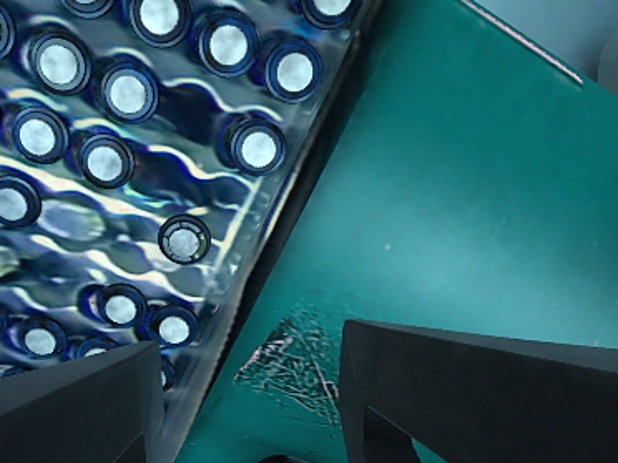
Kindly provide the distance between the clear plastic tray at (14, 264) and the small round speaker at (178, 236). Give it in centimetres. 5.3 cm.
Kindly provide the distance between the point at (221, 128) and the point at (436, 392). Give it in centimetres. 11.3 cm.
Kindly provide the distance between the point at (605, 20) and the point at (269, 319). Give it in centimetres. 95.6 cm.
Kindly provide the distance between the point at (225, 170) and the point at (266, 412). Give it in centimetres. 9.9 cm.
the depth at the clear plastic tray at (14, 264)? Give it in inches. 5.7 in.
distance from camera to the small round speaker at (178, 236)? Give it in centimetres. 14.5 cm.
